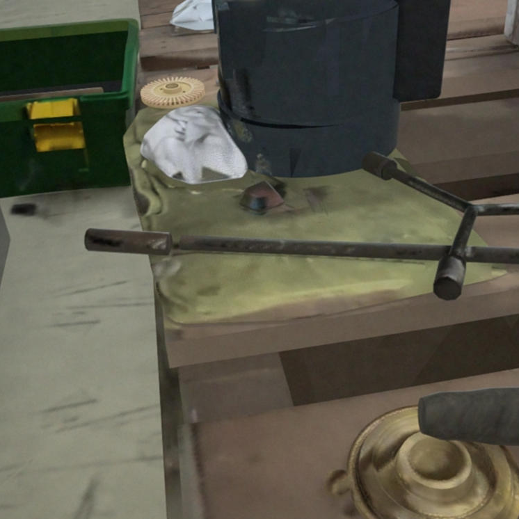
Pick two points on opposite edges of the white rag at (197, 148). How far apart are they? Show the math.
Actual size ≈ 5.8 cm
Edges: (160, 169), (227, 132)
Size in the image = √((227 - 160)² + (169 - 132)²) = 77 px
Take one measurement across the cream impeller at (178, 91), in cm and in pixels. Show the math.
Actual size ≈ 5.9 cm
Edges: (141, 96), (204, 89)
Size in the image = √((204 - 141)² + (96 - 89)²) = 63 px
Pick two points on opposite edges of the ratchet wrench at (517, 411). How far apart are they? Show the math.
Actual size ≈ 2.5 cm
Edges: (517, 386), (517, 445)
Size in the image = 445 - 386 = 59 px
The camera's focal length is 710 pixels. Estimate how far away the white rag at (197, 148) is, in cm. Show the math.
Distance = focal length · actual size / size in the image = 710 · 5.8 / 77 = 53.5 cm
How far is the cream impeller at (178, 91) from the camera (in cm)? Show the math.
Distance = focal length · actual size / size in the image = 710 · 5.9 / 63 = 66.5 cm
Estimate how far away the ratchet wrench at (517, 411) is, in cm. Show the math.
Distance = focal length · actual size / size in the image = 710 · 2.5 / 59 = 30.1 cm
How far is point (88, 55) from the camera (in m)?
1.290
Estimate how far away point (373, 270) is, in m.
0.435
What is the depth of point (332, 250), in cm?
44.4
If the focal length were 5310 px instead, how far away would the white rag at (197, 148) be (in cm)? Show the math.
Distance = focal length · actual size / size in the image = 5310 · 5.8 / 77 = 400.0 cm
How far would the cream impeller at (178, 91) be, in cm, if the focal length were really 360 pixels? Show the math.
Distance = focal length · actual size / size in the image = 360 · 5.9 / 63 = 33.7 cm
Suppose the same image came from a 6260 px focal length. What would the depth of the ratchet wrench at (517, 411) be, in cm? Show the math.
Distance = focal length · actual size / size in the image = 6260 · 2.5 / 59 = 265.3 cm
